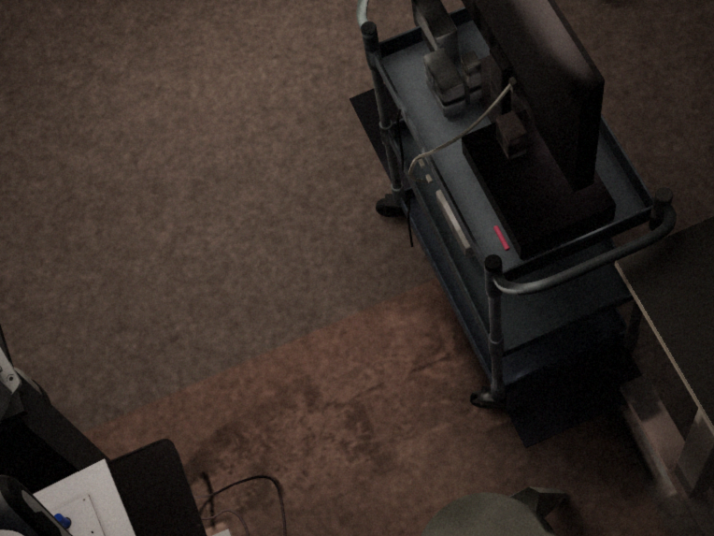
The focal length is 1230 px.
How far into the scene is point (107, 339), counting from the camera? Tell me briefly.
About 3.18 m.

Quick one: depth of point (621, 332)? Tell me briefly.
Approximately 2.89 m.

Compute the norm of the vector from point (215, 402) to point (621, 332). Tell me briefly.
Somewhere around 1.01 m.

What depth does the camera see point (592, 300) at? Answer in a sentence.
The depth is 2.73 m.

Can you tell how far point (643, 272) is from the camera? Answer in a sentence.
It's 2.24 m away.

